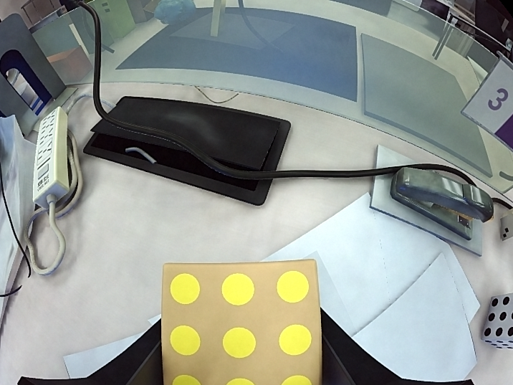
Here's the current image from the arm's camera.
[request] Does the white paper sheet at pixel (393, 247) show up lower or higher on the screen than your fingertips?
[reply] Higher.
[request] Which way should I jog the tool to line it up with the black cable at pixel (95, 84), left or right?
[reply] Left.
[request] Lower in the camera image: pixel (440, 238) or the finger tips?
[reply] The finger tips.
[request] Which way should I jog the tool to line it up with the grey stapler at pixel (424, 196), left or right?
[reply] Right.
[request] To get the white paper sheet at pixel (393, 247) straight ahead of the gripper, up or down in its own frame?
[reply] Down.
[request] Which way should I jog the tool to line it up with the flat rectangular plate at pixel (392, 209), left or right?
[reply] Right.
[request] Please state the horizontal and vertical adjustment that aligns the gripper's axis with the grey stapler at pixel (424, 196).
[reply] 170 millimetres to the right and 30 millimetres up.
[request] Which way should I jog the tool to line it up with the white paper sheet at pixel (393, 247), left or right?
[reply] Right.
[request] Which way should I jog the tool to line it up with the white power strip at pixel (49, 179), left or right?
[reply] Left.
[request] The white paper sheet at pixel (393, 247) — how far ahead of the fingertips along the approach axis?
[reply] 84 millimetres.
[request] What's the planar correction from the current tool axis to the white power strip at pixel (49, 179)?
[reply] 221 millimetres to the left and 43 millimetres up.
